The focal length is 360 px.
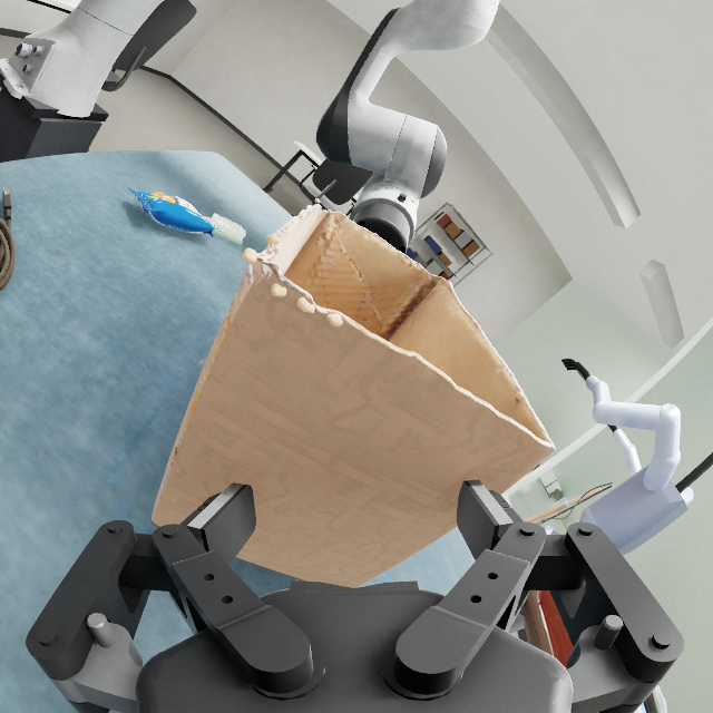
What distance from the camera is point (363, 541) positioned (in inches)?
6.01

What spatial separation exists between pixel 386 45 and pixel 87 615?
22.15 inches

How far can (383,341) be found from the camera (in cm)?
10.2

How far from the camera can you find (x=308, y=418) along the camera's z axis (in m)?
0.114

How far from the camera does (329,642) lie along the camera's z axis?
0.055 metres

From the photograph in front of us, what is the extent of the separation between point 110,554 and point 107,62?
0.593 meters

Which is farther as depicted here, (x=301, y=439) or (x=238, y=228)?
(x=238, y=228)

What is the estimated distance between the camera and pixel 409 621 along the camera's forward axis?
0.201 ft

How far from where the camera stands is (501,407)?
0.171 m

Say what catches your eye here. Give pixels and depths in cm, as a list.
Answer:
- blue snack packet [187, 218]: 35.7 cm
- cardboard box [355, 377]: 10.7 cm

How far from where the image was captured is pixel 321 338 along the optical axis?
101mm

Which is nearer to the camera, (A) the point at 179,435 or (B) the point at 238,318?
(B) the point at 238,318

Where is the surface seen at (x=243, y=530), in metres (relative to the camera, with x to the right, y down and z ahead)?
(-0.042, 0.065, 0.120)

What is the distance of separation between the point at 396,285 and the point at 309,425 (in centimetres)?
23.6

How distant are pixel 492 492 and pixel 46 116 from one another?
620mm

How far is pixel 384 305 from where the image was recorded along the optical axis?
0.336 metres

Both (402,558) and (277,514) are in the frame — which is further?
(402,558)

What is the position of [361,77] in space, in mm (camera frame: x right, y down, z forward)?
(7, -368, 375)
